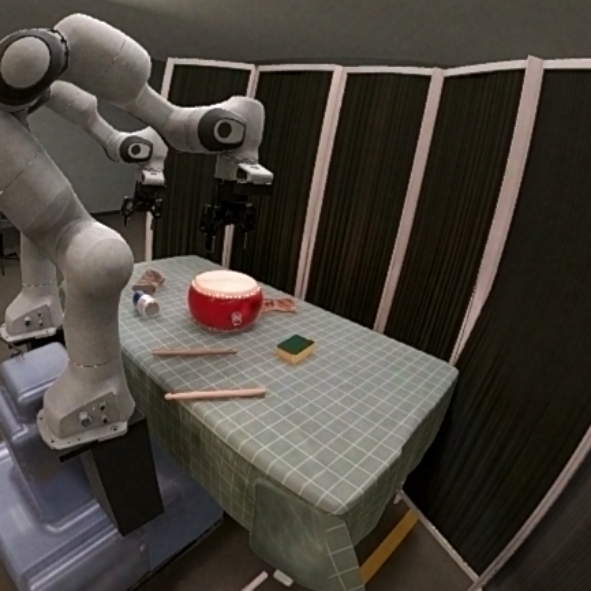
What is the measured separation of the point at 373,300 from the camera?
160.3cm

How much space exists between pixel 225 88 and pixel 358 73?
27.51 inches

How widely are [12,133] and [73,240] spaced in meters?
0.195

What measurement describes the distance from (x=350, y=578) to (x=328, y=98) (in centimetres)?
175.3

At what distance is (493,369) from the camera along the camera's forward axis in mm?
980

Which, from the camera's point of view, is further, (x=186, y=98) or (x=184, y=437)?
(x=186, y=98)

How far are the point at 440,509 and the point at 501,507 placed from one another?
302 millimetres

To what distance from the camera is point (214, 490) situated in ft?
2.561

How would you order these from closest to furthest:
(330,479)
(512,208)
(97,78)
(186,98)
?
(97,78)
(330,479)
(512,208)
(186,98)

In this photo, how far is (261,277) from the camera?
79.43 inches

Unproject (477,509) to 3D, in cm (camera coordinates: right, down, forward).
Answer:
(58.2, 70.4, 96.9)

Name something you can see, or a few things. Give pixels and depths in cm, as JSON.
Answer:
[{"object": "red drum", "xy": [214, 294], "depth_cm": 106.0}]

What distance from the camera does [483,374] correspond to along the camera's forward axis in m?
1.011

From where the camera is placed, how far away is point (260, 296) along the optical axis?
114.7 cm

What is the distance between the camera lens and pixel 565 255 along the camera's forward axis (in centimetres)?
77.1

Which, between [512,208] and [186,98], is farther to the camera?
[186,98]

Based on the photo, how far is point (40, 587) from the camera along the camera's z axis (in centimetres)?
52.5

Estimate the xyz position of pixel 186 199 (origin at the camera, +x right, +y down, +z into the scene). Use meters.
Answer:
(-0.598, -0.519, 1.923)
